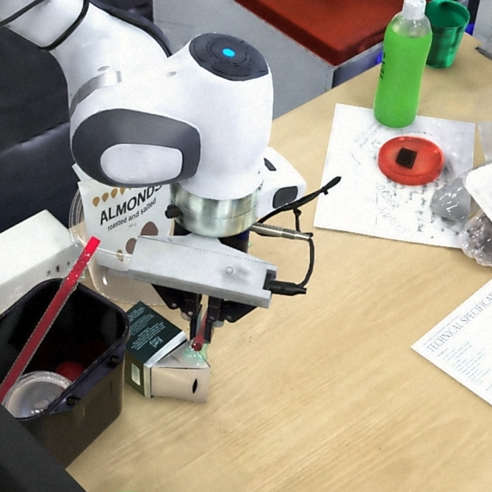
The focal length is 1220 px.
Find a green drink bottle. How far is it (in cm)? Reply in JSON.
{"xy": [400, 45], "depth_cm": 172.9}
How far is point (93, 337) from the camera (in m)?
1.42
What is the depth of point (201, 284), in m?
1.10
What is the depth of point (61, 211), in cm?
276.6
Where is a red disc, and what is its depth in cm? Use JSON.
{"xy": [425, 166], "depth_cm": 176.8}
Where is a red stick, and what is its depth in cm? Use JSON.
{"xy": [194, 352], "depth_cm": 125.7}
